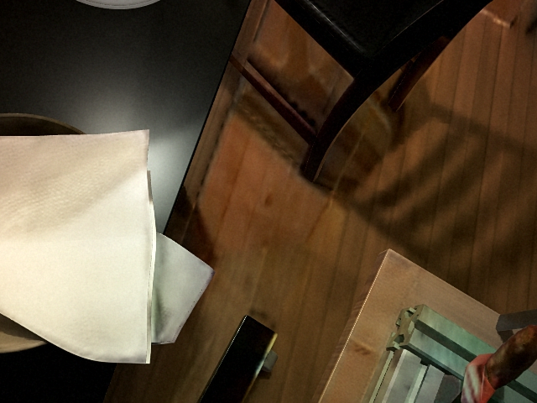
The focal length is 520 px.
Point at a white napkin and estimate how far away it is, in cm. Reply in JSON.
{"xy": [105, 273], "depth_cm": 34.4}
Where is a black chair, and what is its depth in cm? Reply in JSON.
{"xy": [409, 28], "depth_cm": 81.8}
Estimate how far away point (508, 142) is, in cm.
148.4
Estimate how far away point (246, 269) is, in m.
1.218
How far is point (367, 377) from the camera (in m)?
0.436
